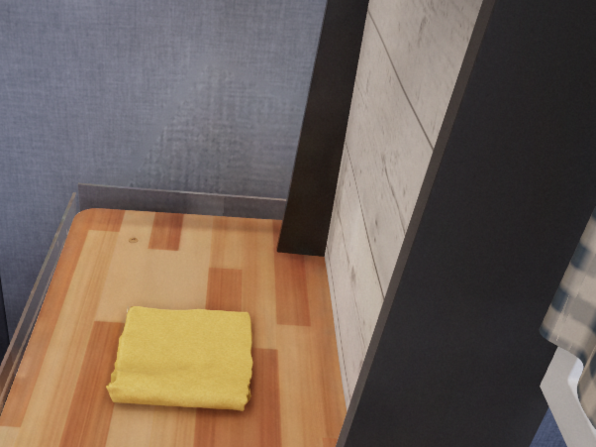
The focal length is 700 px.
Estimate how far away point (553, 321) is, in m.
0.240
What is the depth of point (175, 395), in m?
0.487
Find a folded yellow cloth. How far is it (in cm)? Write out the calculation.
Location: (167, 366)
Opposite edges: (116, 353), (252, 362)
Span in the image = √((252 - 116)² + (362 - 353)²) = 136 px
True span ≈ 10.2 cm
Distance from the camera = focal length × true span / span in the image = 700 × 10.2 / 136 = 52.5 cm
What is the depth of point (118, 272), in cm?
61.9
